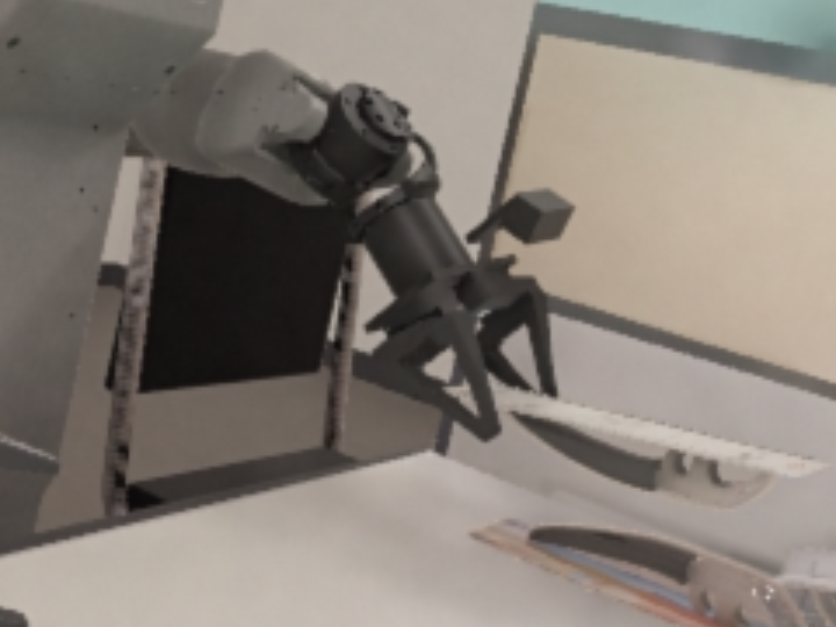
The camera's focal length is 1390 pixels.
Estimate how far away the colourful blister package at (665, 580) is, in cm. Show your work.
Actual size ~ 4.7 cm
Endpoints: (651, 616), (682, 543)
Size in the image = sqrt((682 - 651)**2 + (616 - 543)**2) = 79 px
Depth = focal length * actual size / size in the image = 1390 * 4.7 / 79 = 82.7 cm
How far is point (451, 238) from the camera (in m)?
0.904
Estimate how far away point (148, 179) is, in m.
1.595
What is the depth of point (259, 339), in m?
1.829
